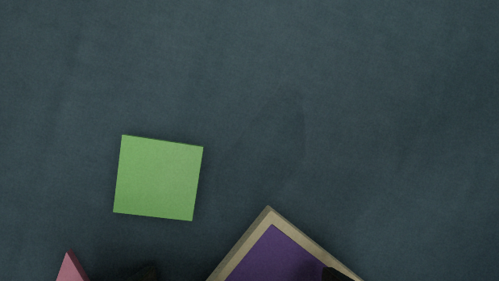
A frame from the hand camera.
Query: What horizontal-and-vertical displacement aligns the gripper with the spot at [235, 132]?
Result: Move 0.2 centimeters to the left and 7.5 centimeters up.
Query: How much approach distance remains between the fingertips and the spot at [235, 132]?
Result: It's 1.8 centimeters.
